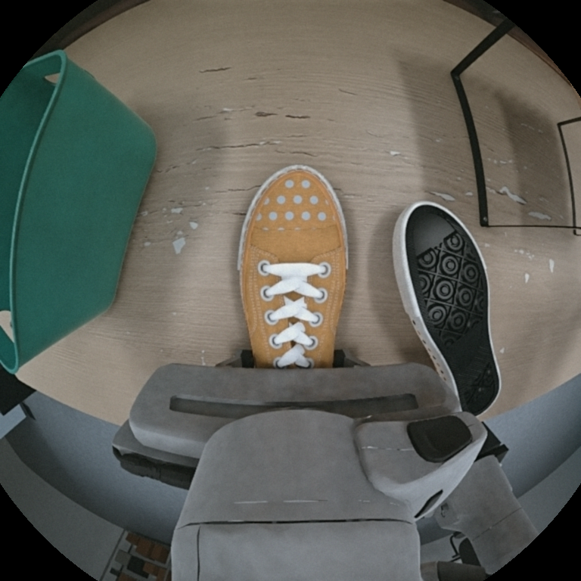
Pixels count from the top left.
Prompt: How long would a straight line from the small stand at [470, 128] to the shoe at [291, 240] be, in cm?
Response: about 25.4cm

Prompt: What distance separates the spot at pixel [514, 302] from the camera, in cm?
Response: about 21.9cm

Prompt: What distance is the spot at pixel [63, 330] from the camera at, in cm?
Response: about 14.1cm

